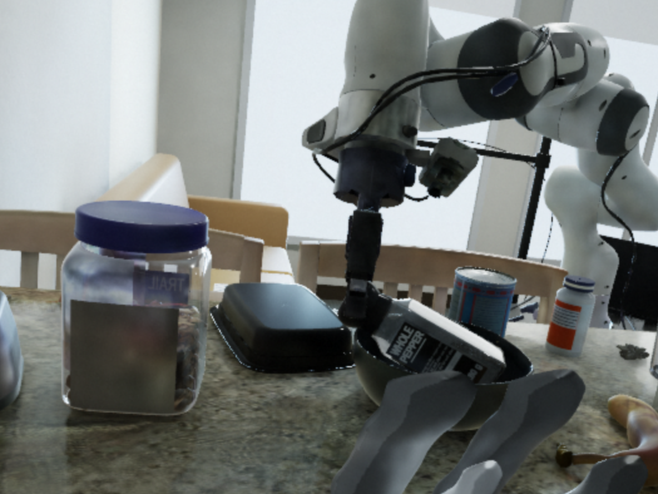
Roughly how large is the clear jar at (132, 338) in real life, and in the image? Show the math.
Physical size ≈ 14.4 cm
Edge pixels: (129, 413), (137, 253)
Apparent size = sqrt((137 - 129)^2 + (413 - 253)^2) = 160 px
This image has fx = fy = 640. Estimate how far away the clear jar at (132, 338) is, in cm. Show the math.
Distance from the camera = focal length * physical size / apparent size = 640 * 14.4 / 160 = 57.6 cm
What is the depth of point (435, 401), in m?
0.229
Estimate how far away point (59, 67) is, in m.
1.616
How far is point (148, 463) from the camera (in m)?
0.505
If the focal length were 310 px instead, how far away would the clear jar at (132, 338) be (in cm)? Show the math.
Distance from the camera = focal length * physical size / apparent size = 310 * 14.4 / 160 = 27.9 cm
